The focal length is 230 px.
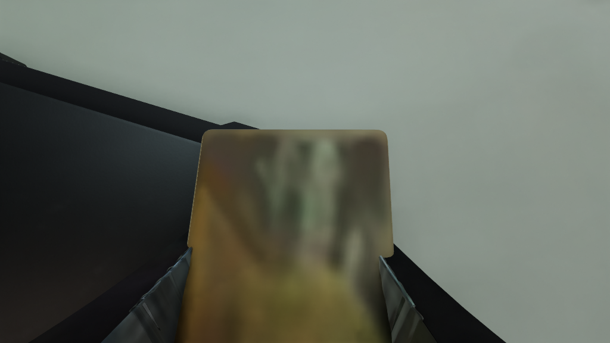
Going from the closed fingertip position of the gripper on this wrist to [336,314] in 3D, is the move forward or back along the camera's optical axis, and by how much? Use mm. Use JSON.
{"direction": "back", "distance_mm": 30}

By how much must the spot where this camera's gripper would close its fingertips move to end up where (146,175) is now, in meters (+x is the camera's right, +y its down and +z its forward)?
(-0.082, -0.020, 0.037)

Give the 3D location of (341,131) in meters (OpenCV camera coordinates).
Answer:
(0.012, -0.013, 0.078)

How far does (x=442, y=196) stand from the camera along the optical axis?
15.8 cm

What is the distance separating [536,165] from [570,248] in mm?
57

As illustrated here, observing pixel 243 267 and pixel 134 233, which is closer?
pixel 243 267

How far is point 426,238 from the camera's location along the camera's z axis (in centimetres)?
15.4

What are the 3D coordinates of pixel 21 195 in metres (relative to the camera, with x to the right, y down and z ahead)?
(-0.155, 0.013, 0.128)

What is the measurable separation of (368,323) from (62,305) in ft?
0.52

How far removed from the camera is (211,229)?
6.9 centimetres

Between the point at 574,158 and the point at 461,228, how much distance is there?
3.73 inches

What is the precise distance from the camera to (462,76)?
0.555 ft

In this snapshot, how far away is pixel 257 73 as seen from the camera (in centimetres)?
16.9

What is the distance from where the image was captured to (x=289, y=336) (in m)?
0.06

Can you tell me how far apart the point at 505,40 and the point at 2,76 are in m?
0.34

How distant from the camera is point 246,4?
0.578 ft

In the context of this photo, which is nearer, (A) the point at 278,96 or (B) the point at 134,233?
(B) the point at 134,233

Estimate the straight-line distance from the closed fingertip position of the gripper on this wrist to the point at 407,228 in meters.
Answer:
0.10

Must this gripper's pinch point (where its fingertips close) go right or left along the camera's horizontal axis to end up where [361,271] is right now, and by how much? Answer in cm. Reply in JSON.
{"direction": "right", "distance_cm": 2.1}

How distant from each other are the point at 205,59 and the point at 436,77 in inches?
6.60

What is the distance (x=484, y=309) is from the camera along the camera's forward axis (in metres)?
0.15

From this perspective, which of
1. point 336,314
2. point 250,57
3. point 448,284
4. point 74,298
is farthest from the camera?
point 250,57

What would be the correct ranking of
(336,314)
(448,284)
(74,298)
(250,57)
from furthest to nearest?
(250,57) → (448,284) → (74,298) → (336,314)

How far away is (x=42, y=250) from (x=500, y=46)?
31.8 cm

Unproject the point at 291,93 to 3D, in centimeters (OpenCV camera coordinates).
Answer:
(-1.0, -5.5, 16.7)

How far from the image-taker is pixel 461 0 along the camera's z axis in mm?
177
